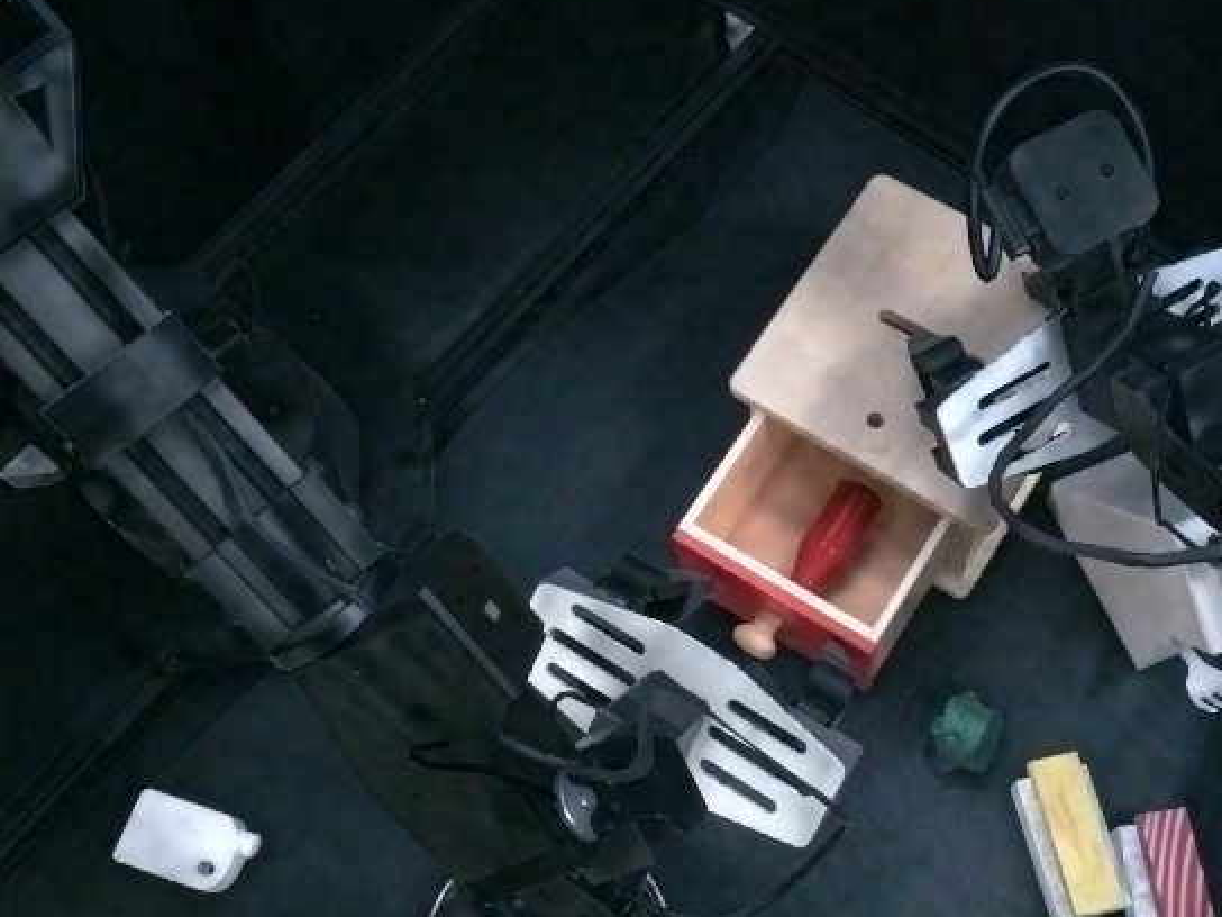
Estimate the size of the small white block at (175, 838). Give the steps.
Physical size ~ 6.3 cm
Edges: (125, 822), (244, 862)
Apparent size = sqrt((244 - 125)**2 + (862 - 822)**2) = 126 px
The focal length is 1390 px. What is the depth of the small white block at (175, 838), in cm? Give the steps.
Depth = focal length * physical size / apparent size = 1390 * 6.3 / 126 = 69.5 cm
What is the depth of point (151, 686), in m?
0.730
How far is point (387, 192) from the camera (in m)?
0.867
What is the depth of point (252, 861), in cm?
71.1
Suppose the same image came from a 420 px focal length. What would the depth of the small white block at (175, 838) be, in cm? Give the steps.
Depth = focal length * physical size / apparent size = 420 * 6.3 / 126 = 21.0 cm
